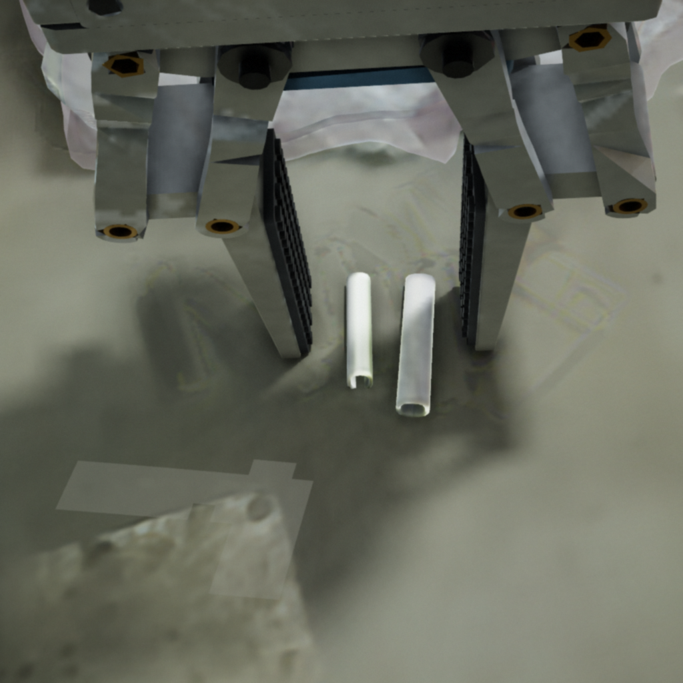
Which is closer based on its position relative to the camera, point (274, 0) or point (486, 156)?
point (274, 0)

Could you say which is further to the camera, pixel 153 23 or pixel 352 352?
pixel 352 352

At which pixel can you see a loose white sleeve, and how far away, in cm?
(419, 362), 30.7 cm

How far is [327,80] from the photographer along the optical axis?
0.202 m

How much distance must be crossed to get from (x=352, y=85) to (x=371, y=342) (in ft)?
0.388

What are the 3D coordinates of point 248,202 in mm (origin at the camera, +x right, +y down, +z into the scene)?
(-16, -24, 229)

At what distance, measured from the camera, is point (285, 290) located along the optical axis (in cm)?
28.0

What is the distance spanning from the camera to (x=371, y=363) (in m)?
0.309

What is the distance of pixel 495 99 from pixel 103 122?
6.0 centimetres

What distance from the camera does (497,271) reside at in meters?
0.271

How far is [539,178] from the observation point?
22.3cm

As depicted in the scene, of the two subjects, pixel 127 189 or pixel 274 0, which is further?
pixel 127 189

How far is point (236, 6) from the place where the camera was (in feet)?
0.550

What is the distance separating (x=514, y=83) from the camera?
0.238m

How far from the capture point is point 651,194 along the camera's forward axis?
229mm

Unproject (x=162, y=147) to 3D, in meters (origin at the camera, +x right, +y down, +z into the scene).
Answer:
(-0.032, -0.035, 0.238)

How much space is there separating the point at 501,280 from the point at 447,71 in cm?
9.6
